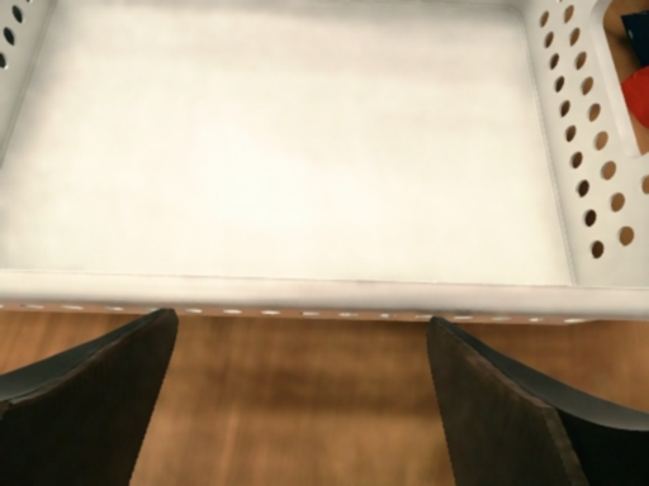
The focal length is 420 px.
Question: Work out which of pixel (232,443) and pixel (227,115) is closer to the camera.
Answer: Closer: pixel (232,443)

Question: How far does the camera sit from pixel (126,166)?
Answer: About 0.202 m from the camera.

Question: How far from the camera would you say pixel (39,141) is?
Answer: Somewhere near 0.205 m.

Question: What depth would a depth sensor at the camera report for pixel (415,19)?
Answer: I'd say 0.244 m.

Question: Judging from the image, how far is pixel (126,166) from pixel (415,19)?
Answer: ~0.181 m

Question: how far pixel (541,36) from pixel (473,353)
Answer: Looks like 0.198 m.

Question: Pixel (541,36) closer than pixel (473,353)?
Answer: No.

